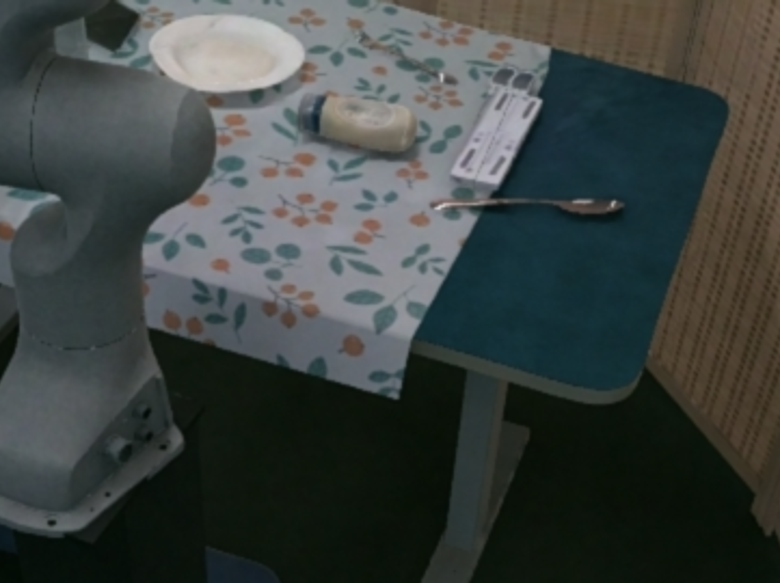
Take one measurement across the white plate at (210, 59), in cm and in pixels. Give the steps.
Real span ≈ 20.3 cm
Edge pixels: (151, 53), (304, 53)
Span in the image = 304 − 151 = 153 px
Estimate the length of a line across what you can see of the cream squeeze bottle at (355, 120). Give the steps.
Real span ≈ 12.2 cm
Edge pixels: (320, 115), (416, 131)
Span in the image = √((416 − 320)² + (131 − 115)²) = 97 px
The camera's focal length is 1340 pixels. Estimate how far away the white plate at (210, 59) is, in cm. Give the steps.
Depth = focal length × real span ÷ span in the image = 1340 × 20.3 ÷ 153 = 177.8 cm
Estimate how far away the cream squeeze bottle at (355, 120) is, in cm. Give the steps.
Depth = focal length × real span ÷ span in the image = 1340 × 12.2 ÷ 97 = 168.5 cm
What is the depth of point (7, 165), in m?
1.051
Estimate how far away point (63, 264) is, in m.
1.113
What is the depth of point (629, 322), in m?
1.503
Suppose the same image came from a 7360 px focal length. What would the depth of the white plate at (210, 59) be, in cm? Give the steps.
Depth = focal length × real span ÷ span in the image = 7360 × 20.3 ÷ 153 = 976.5 cm
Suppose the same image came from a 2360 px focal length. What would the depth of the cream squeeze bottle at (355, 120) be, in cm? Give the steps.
Depth = focal length × real span ÷ span in the image = 2360 × 12.2 ÷ 97 = 296.8 cm
